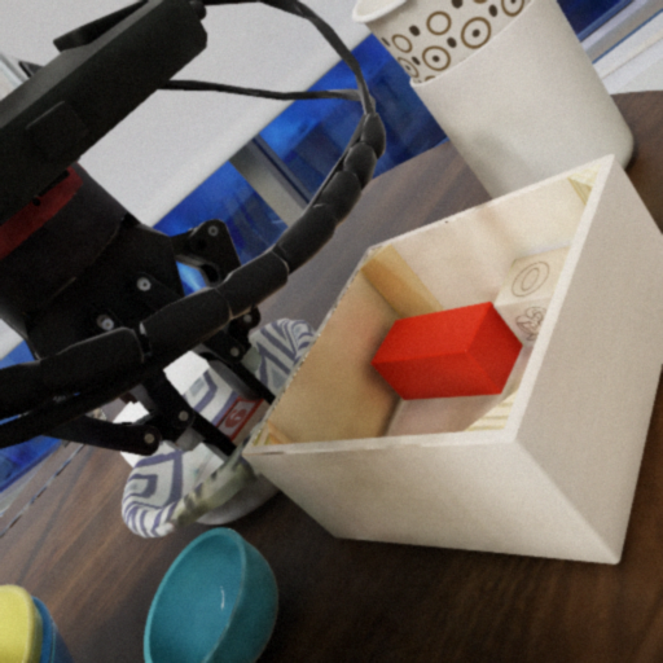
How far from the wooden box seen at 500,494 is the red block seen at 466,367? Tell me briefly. 8.7 cm or so.
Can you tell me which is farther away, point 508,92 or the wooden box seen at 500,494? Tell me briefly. Point 508,92 is the farther one.
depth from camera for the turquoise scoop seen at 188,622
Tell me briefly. Close to 29.2 cm.
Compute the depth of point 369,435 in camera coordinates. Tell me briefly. Roughly 31.1 cm from the viewpoint.
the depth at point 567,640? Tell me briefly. Point 567,640 sits about 19.1 cm away.
